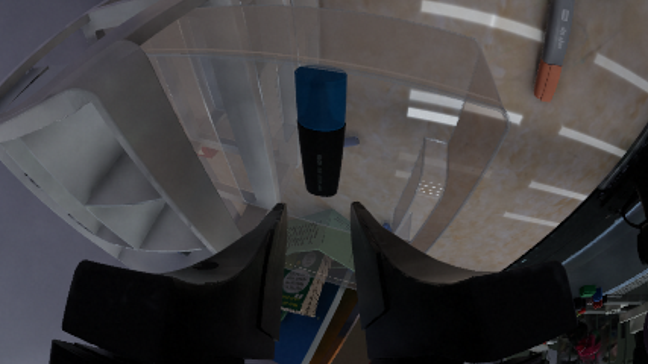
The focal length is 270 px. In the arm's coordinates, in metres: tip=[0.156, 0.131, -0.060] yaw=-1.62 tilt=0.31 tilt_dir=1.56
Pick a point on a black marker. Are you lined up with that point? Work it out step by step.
Black marker: at (314, 152)
Where the gripper would land: (336, 148)
Error right in the image ≈ -0.013 m
Error up in the image ≈ -0.004 m
Image right, in the arm's axes = (cos(yaw), sin(yaw)) = (cos(-1.62), sin(-1.62)) = (-0.049, -0.999)
Image up, in the arm's axes = (-sin(yaw), cos(yaw)) = (0.999, -0.049)
Move = error right × image right + error up × image up = -0.013 × (-0.049, -0.999) + (-0.004) × (0.999, -0.049) = (-0.003, 0.013) m
Target = tip + move = (0.156, 0.131) + (-0.003, 0.013) = (0.153, 0.144) m
Length of the move = √((-0.003)² + 0.013²) = 0.013 m
Lined up (within 0.02 m)? 0.013 < 0.02, so yes
